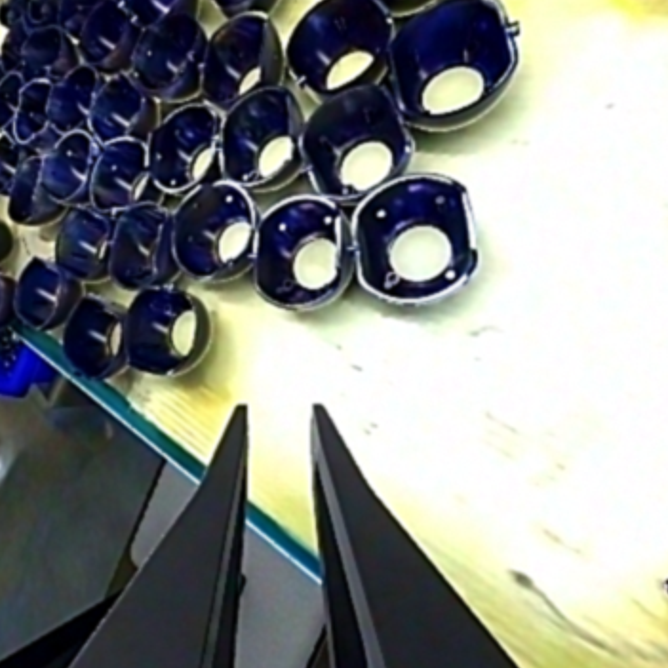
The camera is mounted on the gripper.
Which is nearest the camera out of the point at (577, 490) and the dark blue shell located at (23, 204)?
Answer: the point at (577, 490)
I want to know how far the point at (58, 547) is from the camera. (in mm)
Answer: about 1264 mm
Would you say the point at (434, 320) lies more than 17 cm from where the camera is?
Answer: yes
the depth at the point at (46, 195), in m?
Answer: about 0.309 m
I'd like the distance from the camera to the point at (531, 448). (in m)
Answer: about 0.212 m
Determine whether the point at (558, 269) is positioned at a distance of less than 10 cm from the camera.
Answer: no
